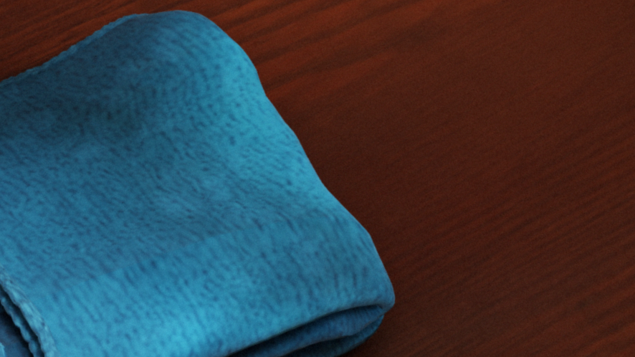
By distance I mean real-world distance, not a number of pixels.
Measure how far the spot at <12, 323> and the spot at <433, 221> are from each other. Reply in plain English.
About 16.9 cm.
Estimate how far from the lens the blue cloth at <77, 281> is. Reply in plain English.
About 102.0 cm from the camera.
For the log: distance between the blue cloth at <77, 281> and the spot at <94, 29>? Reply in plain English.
My estimate is 22.7 cm.
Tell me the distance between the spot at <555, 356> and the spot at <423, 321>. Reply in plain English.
Best guess: 4.4 cm.
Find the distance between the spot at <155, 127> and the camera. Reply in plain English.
Around 108.6 cm.
